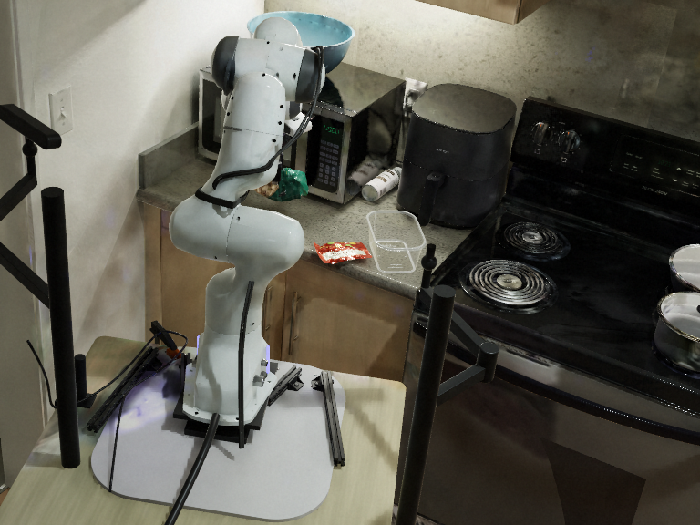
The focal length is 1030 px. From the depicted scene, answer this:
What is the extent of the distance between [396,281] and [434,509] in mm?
606

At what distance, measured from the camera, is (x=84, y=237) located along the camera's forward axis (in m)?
2.63

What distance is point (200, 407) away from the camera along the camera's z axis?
1.97m

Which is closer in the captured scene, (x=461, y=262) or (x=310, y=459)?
(x=310, y=459)

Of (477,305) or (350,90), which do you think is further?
(350,90)

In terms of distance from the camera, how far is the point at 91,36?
2.40 metres

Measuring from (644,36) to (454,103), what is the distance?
1.660 ft

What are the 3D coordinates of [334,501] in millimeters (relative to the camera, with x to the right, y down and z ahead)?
(-29, 442, 1894)

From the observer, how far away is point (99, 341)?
2.23 metres

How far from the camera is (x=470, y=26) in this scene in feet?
9.06

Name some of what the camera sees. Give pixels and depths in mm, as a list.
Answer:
- red sachet (335, 249): 2553 mm
- clear plastic container (407, 230): 2637 mm
- black air fryer (462, 158): 2627 mm
- white can (372, 189): 2810 mm
- pot (669, 345): 2184 mm

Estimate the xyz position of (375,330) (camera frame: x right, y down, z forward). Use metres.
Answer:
(0.066, 0.174, 2.625)

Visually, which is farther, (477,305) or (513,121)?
(513,121)

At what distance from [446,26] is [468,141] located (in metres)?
0.39

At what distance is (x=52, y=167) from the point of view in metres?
2.43

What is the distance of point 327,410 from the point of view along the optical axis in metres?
2.07

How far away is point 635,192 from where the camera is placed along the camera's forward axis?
259.7 cm
